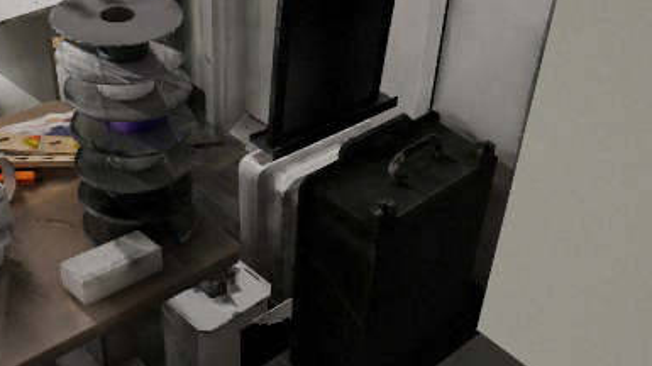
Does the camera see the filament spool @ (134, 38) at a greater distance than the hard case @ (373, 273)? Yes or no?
No.
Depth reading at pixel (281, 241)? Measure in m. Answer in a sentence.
The camera is 2.27 m from pixel (281, 241).
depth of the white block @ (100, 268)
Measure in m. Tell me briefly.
Around 1.39 m.
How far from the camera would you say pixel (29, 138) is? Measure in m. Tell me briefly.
1.72 m from the camera.
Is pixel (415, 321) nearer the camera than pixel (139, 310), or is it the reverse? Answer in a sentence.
Pixel (139, 310) is closer.
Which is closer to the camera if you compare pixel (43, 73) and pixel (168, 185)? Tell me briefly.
Going with pixel (168, 185).
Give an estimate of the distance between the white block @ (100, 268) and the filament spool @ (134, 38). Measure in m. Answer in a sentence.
My estimate is 0.38 m.
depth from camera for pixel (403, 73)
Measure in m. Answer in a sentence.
It's 2.47 m away.
